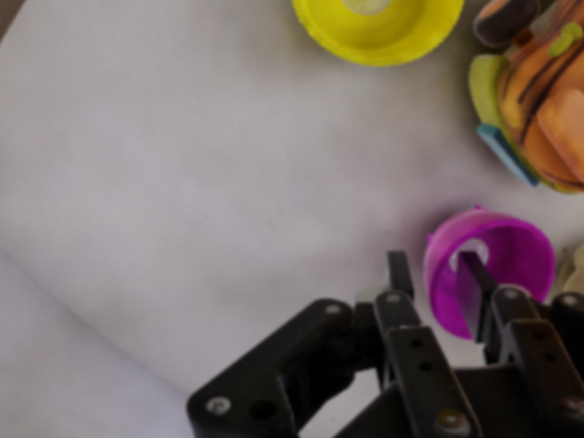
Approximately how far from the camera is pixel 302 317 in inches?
4.58

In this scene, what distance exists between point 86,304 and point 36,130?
9.0cm

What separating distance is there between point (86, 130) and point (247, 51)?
0.080m

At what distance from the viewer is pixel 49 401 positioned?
15.7 cm

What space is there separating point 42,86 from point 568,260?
275mm

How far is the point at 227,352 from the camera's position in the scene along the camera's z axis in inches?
8.46

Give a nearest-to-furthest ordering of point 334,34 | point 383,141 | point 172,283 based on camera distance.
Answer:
point 334,34 < point 383,141 < point 172,283

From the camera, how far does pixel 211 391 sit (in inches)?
3.48

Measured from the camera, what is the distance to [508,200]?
0.600 feet

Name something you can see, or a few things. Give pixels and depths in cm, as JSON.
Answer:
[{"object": "orange tiger toy car", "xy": [553, 78], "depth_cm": 11.4}]

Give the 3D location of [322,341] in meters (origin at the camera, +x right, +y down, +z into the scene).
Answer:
(0.007, 0.033, 0.110)

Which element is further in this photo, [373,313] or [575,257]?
[575,257]

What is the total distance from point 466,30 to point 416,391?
0.481 feet

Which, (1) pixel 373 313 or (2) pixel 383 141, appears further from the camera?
(2) pixel 383 141

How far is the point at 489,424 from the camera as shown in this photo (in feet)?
0.235

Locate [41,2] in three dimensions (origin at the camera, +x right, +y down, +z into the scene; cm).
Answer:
(-11.8, -9.3, 15.1)

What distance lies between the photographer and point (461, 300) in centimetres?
15.4

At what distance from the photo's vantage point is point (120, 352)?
0.213 m
